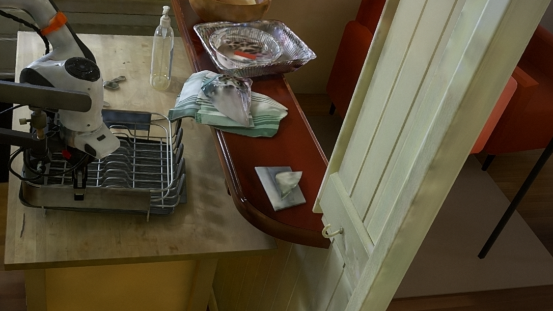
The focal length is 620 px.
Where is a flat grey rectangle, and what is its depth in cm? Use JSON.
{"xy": [279, 196], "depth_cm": 145.7}
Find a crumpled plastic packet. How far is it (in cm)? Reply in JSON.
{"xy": [223, 92], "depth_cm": 165.5}
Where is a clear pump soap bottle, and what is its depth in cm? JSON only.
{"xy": [162, 52], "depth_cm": 190.4}
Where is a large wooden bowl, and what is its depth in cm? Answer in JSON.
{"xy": [248, 0], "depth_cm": 212.2}
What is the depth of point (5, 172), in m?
2.851
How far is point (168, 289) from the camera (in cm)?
175.9
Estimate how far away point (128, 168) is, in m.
1.594
